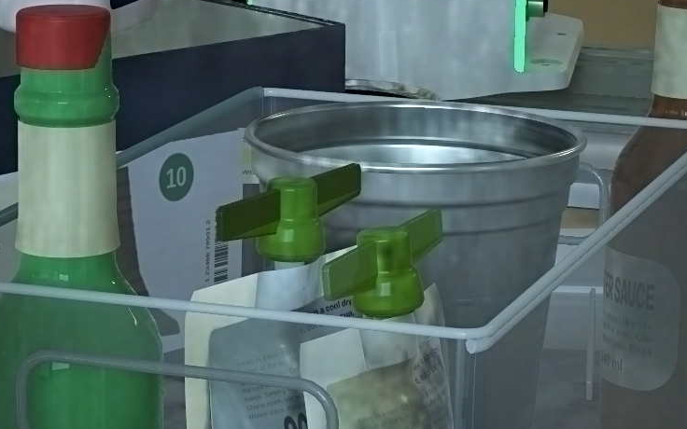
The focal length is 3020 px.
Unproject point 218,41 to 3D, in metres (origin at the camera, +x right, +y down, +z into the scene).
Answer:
(-0.048, -0.067, 1.175)

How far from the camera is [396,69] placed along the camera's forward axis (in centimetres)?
150.8

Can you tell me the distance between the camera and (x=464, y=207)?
0.83 metres

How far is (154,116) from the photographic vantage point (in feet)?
3.46

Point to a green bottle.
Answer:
(64,200)

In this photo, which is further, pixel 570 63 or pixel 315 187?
pixel 570 63

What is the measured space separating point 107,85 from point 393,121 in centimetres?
19.5

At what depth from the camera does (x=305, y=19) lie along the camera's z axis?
113.5 centimetres

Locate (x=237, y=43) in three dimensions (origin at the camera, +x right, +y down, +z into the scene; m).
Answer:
(-0.038, -0.061, 1.079)

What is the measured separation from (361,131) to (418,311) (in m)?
0.16

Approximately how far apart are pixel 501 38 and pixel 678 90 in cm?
55.5

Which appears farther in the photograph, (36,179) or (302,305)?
(302,305)

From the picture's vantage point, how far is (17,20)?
28.72 inches

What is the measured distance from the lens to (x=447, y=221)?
831 mm

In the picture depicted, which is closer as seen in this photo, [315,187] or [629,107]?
[315,187]

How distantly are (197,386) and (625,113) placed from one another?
0.90m

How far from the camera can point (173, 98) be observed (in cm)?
106.0

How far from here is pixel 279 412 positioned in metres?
0.78
